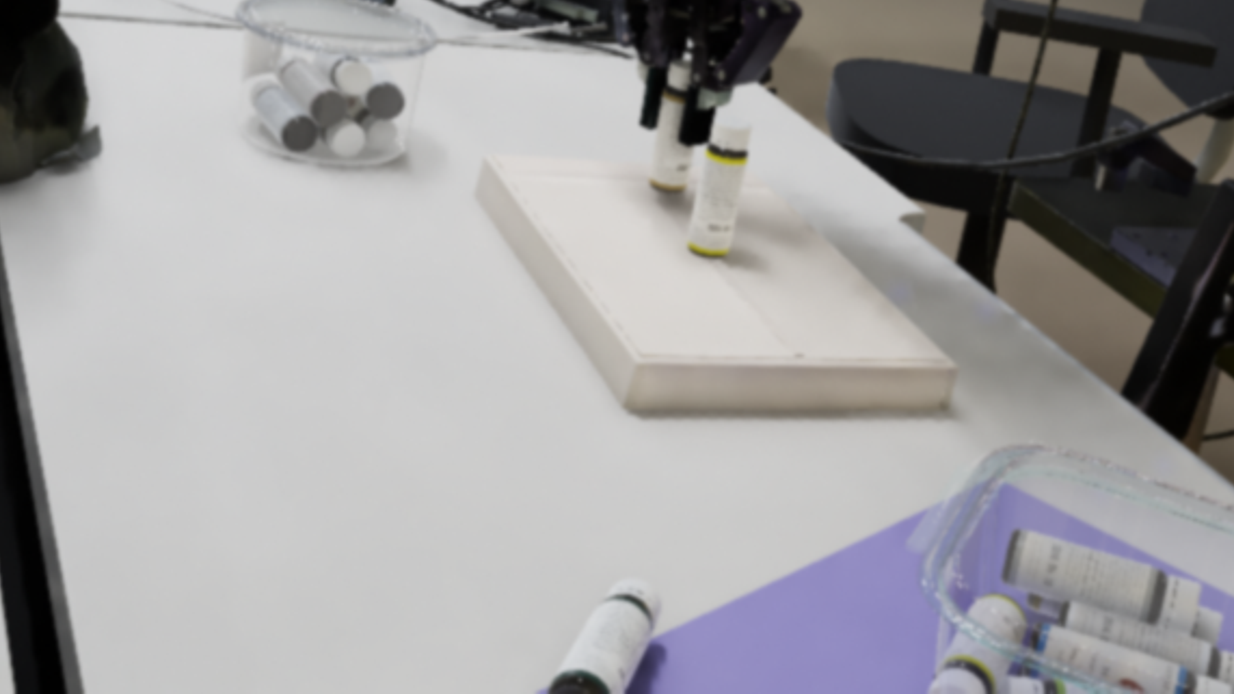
I need the length of the clear round tub at (316, 85).
approximately 10.5 cm
In terms of depth, which comes first from the camera: the clear round tub at (316, 85) or the wooden tray at (699, 325)?
the wooden tray
How wide must the gripper open to fit around the clear round tub at (316, 85)?
approximately 6.9 cm
Tell me the distance from the viewpoint to the white vial at (666, 176).
approximately 113.9 cm
